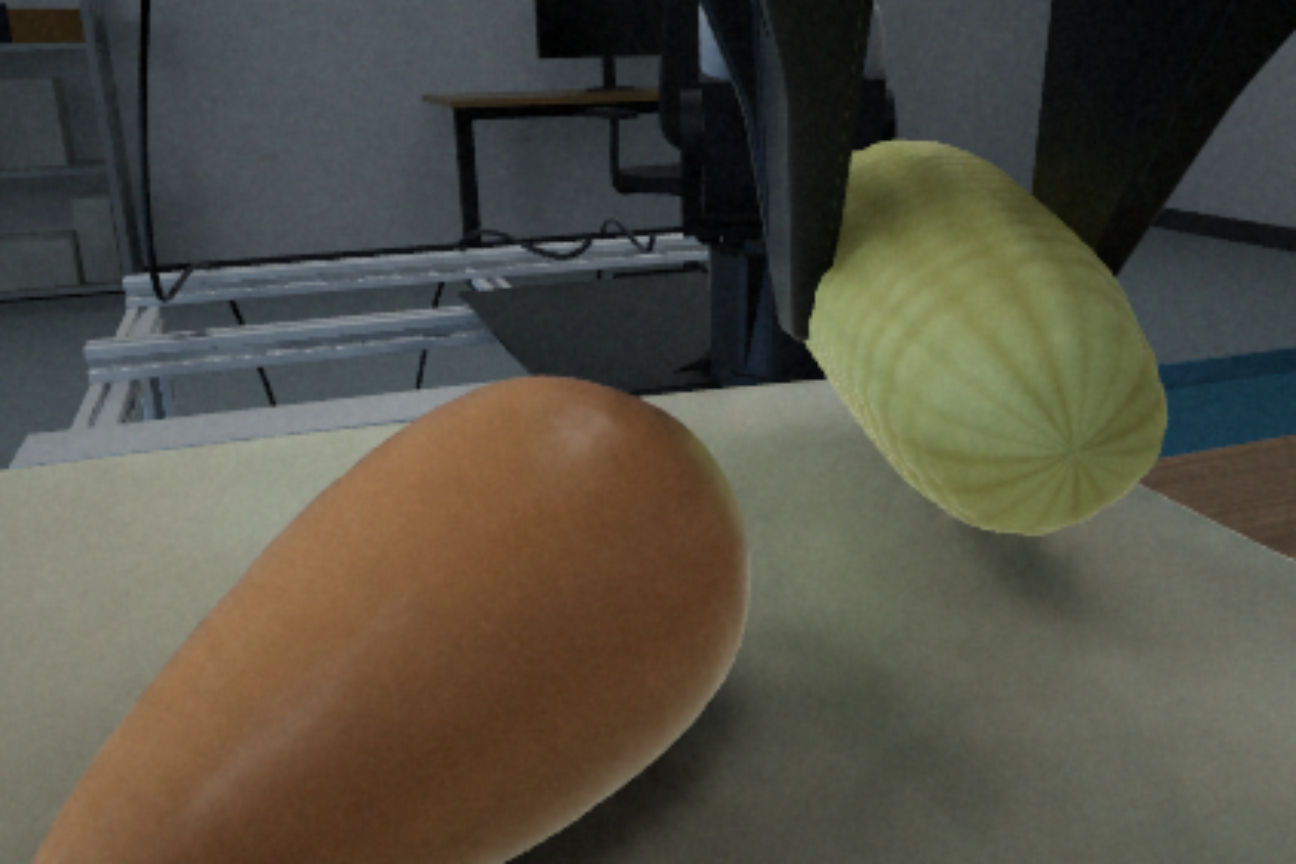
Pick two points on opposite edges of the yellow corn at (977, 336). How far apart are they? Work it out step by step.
Real size ≈ 2.8 cm
Opposite edges: (873, 441), (1078, 236)
Size in the image = √((1078 - 873)² + (441 - 236)²) = 290 px
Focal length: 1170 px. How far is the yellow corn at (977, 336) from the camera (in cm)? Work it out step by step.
Depth = focal length · real size / size in the image = 1170 · 2.8 / 290 = 11.3 cm
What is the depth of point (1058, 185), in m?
0.143
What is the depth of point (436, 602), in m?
0.069
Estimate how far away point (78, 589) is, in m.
0.129
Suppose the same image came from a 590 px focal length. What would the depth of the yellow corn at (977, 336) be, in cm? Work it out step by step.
Depth = focal length · real size / size in the image = 590 · 2.8 / 290 = 5.7 cm
